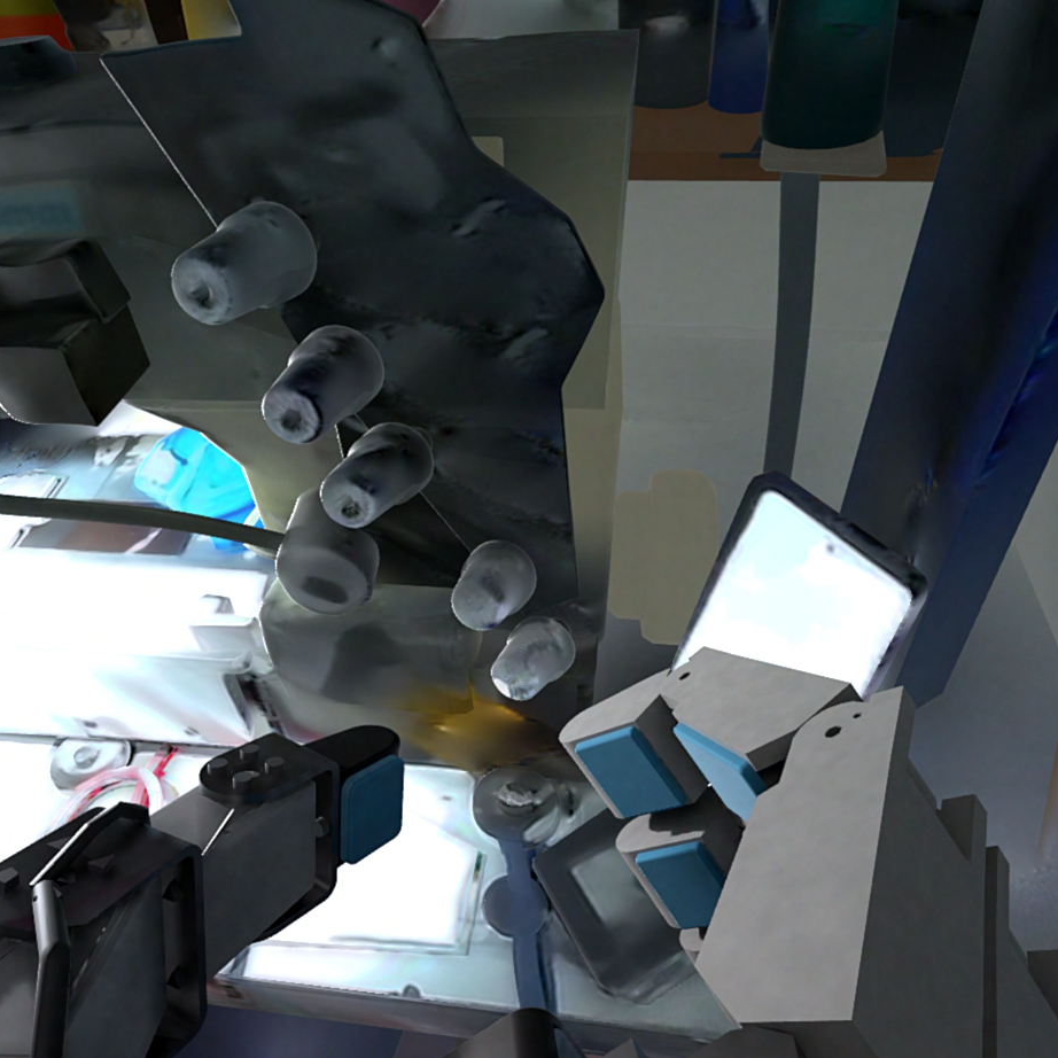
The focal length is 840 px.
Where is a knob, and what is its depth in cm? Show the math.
Location: (296, 399)
Endpoints: (292, 353), (353, 414)
Size in pixels = √((353 − 292)² + (414 − 353)²) = 86 px
Real size ≈ 2.4 cm
Depth = focal length × real size / size in pixels = 840 × 2.4 / 86 = 23.4 cm
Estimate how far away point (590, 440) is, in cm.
29.9
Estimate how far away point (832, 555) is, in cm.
28.6
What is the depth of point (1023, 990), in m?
0.122
